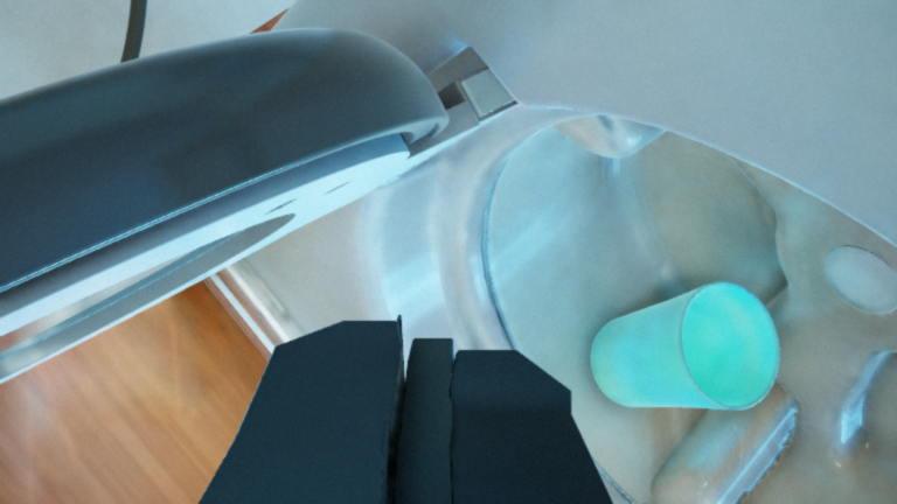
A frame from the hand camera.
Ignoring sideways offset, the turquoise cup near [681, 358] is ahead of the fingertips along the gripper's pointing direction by 218 mm.
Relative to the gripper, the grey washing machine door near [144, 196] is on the left.
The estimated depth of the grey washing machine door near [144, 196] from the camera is 140 mm.
